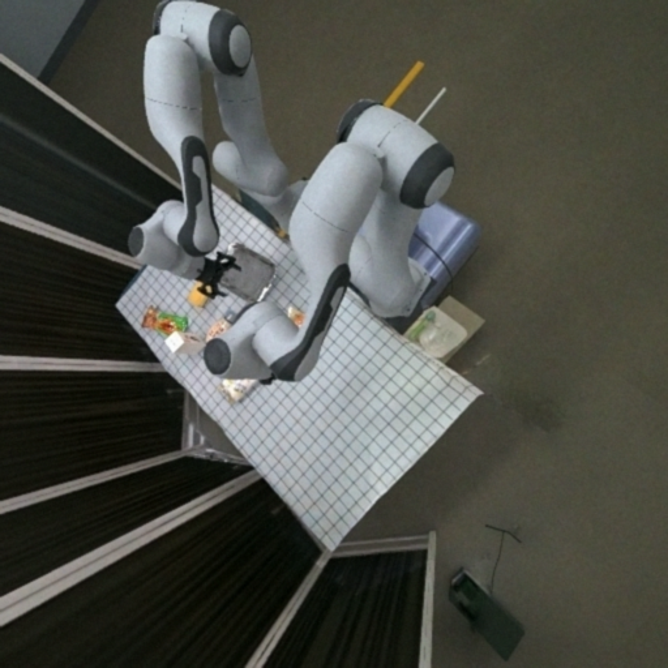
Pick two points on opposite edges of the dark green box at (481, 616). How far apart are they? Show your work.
Real size ≈ 16.7 cm
Edges: (472, 626), (497, 601)
Apparent size = √((497 - 472)² + (626 - 601)²) = 35 px
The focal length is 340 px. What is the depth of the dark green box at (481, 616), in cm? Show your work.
Depth = focal length · real size / apparent size = 340 · 16.7 / 35 = 162.2 cm
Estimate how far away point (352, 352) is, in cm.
121.4
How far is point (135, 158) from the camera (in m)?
1.753
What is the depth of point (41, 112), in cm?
136.4
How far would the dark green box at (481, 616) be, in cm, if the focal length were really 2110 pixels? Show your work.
Depth = focal length · real size / apparent size = 2110 · 16.7 / 35 = 1006.8 cm
